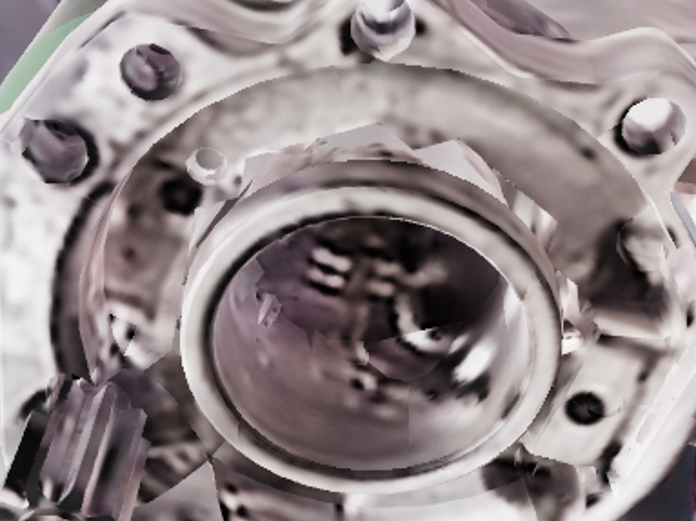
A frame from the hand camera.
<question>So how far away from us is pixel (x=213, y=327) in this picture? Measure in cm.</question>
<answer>15.0 cm or so.</answer>
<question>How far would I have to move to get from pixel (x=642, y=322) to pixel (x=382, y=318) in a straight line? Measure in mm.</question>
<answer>Around 40 mm.</answer>
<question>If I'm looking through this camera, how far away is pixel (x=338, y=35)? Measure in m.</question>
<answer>Around 0.130 m.</answer>
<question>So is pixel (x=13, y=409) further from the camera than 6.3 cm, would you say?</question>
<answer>yes</answer>
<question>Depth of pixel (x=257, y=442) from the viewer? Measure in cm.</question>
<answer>15.8 cm from the camera.</answer>
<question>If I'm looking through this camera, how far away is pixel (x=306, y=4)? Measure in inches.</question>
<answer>5.3 in from the camera.</answer>
